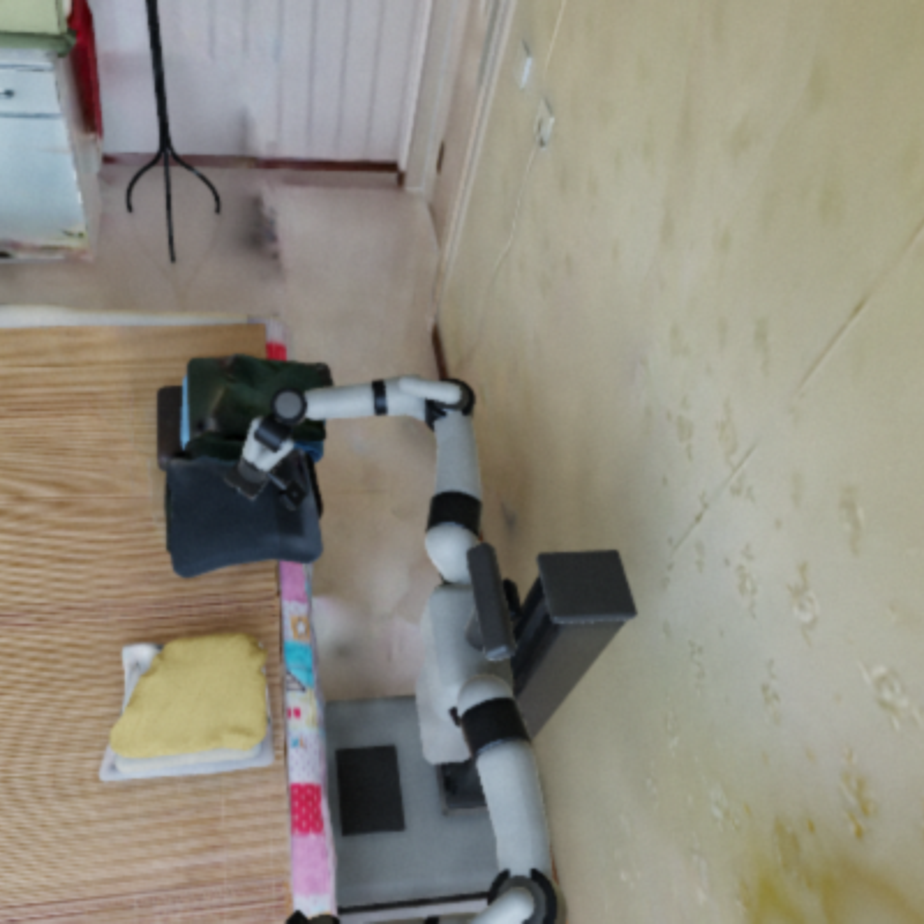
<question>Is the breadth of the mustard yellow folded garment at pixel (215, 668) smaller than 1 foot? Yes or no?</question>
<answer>Yes</answer>
